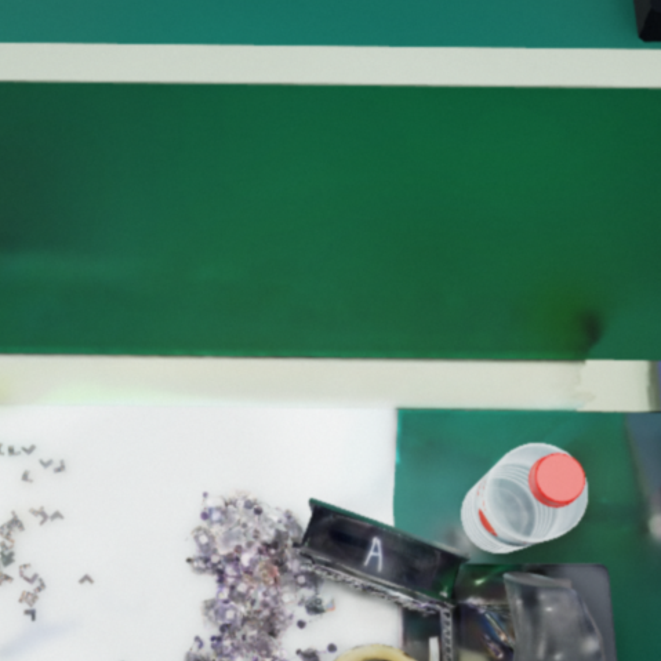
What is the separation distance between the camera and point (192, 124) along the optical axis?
2.611 ft

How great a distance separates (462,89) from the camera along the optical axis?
0.80 meters

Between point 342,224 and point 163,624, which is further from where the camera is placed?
point 342,224

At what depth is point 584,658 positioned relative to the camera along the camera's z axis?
0.47m

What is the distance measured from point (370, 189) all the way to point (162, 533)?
0.38 meters

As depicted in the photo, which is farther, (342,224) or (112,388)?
(342,224)

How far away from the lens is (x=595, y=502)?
25.45 inches

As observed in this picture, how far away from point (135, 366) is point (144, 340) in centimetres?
2.8

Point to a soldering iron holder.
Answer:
(552, 632)

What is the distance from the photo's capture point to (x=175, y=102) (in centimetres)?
80.6

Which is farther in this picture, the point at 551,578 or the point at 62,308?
the point at 62,308

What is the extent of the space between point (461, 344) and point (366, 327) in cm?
9.1

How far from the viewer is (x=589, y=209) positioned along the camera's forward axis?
2.445 feet

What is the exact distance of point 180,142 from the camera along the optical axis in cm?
78.9

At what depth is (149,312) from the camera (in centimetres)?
72.6

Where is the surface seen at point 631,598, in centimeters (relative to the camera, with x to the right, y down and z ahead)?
(25.6, 22.8, 61.8)

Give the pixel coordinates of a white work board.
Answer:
(120, 453)

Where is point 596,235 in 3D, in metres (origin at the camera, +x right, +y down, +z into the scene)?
(0.263, -0.093, 0.735)

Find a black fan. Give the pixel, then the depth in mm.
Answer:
(344, 552), 531 mm

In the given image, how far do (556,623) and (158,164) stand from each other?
57.0cm
